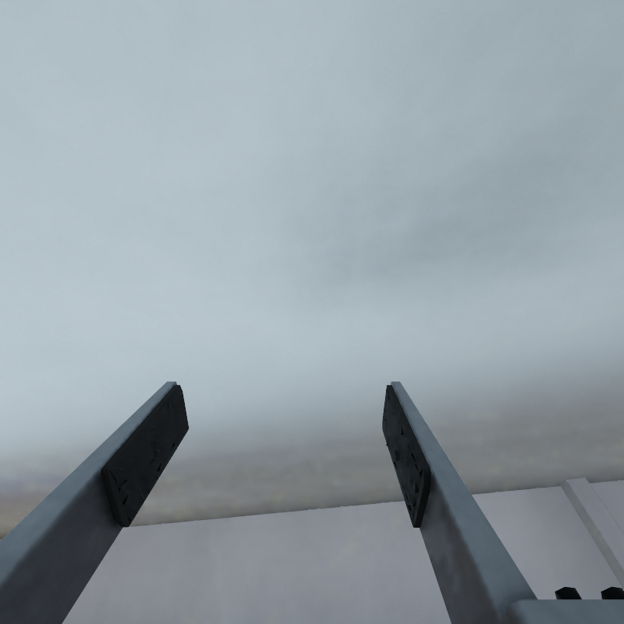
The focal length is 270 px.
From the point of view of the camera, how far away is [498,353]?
0.260m

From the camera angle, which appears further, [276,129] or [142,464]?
[276,129]

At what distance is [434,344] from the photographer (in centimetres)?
25.2

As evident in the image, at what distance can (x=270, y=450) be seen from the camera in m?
0.395

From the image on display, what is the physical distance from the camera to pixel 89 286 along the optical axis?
0.208 metres

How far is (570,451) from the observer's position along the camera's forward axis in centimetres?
41.4

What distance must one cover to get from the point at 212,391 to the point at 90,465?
231 mm

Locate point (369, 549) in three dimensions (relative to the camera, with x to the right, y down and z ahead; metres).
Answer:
(0.117, 0.482, 0.520)

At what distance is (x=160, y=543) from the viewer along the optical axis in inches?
24.60

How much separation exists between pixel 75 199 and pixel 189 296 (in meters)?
0.085

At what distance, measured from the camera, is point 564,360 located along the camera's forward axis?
0.268 meters

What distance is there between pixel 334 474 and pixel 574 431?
0.363 metres

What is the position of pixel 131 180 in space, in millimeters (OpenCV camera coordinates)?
(-102, -73, 162)

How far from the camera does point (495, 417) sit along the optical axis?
340 millimetres

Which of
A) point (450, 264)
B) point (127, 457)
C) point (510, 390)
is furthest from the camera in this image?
point (510, 390)

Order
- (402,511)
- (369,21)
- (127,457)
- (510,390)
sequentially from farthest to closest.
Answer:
(402,511), (510,390), (369,21), (127,457)

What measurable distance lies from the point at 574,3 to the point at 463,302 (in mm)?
159

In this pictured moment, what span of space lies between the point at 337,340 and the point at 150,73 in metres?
0.202

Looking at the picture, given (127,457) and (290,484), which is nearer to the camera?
(127,457)

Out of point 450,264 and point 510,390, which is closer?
point 450,264

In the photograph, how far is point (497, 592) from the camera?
0.047 metres

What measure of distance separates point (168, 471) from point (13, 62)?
498 millimetres

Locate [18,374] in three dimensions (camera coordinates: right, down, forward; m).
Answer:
(-0.291, 0.065, 0.275)
